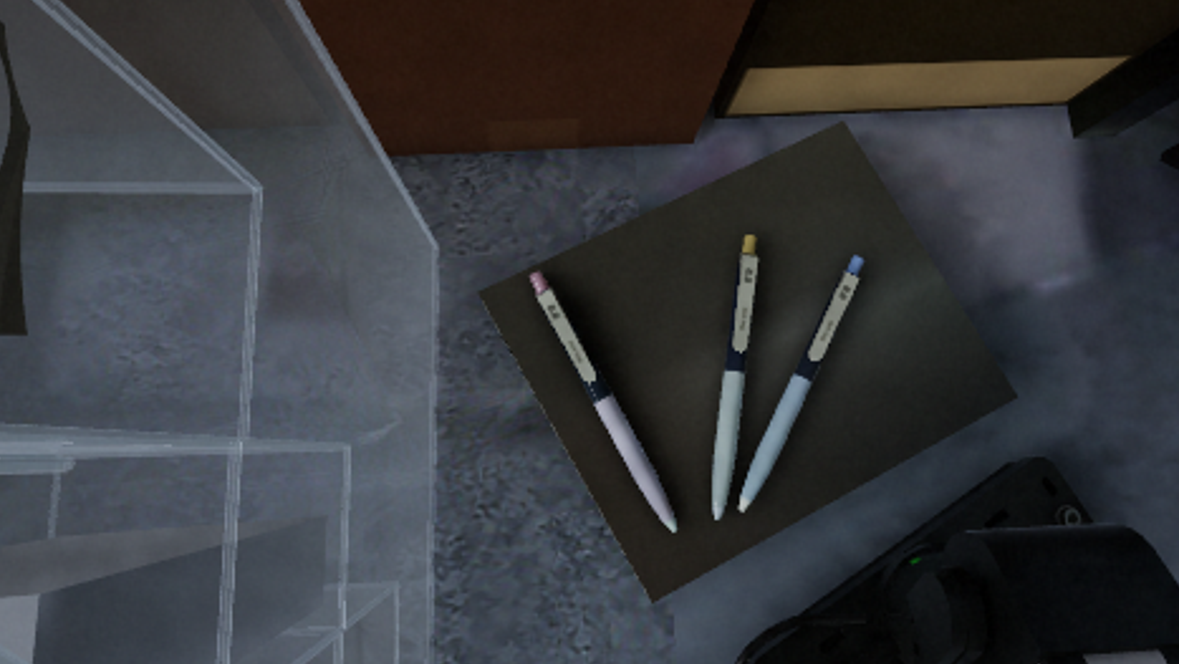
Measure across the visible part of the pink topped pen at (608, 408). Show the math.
Real size ≈ 14.4 cm
Edges: (534, 273), (674, 529)
Size in the image = sqrt((674 - 534)^2 + (529 - 273)^2) = 292 px
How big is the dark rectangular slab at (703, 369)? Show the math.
Real size ≈ 22.0 cm
Edges: (565, 448), (923, 246)
Size in the image = sqrt((923 - 565)^2 + (448 - 246)^2) = 411 px
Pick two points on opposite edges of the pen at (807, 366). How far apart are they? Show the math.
Real size ≈ 14.4 cm
Edges: (741, 509), (858, 257)
Size in the image = sqrt((858 - 741)^2 + (509 - 257)^2) = 278 px
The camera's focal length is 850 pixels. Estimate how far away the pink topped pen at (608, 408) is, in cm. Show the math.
Depth = focal length * real size / size in the image = 850 * 14.4 / 292 = 41.9 cm
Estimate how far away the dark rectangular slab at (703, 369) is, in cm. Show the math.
Depth = focal length * real size / size in the image = 850 * 22.0 / 411 = 45.5 cm
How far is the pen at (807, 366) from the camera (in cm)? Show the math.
Depth = focal length * real size / size in the image = 850 * 14.4 / 278 = 44.0 cm
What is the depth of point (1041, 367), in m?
0.500
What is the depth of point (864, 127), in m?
0.516
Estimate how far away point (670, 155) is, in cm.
50.0
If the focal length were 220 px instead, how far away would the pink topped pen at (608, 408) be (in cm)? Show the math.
Depth = focal length * real size / size in the image = 220 * 14.4 / 292 = 10.8 cm
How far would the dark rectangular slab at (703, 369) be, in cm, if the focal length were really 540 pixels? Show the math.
Depth = focal length * real size / size in the image = 540 * 22.0 / 411 = 28.9 cm
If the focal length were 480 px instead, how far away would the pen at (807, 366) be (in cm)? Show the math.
Depth = focal length * real size / size in the image = 480 * 14.4 / 278 = 24.9 cm
